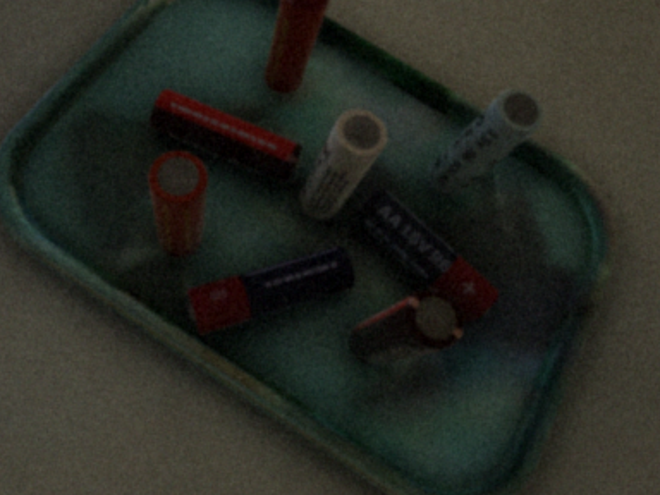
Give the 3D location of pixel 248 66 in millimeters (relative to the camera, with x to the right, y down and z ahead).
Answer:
(-29, -64, 192)

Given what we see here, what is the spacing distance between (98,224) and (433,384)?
112 mm

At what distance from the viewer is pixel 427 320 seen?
0.129 m

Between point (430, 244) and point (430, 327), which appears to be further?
point (430, 244)

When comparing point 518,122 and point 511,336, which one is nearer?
point 518,122

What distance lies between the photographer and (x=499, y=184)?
0.201 m

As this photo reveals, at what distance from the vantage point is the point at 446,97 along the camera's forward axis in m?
0.200

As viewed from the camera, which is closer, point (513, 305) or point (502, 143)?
point (502, 143)

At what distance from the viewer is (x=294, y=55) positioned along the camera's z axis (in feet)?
0.559

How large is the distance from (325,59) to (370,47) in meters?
0.016

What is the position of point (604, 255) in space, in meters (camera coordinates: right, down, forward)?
(0.088, 0.002, 0.196)

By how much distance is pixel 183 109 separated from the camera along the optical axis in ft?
0.548

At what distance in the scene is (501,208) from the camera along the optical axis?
0.199 meters

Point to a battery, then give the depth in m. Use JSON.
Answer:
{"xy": [404, 334], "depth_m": 0.131}

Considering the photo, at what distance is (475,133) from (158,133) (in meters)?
0.098

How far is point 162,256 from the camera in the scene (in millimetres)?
166

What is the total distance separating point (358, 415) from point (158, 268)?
0.237 feet

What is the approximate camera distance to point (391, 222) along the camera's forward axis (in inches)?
6.83
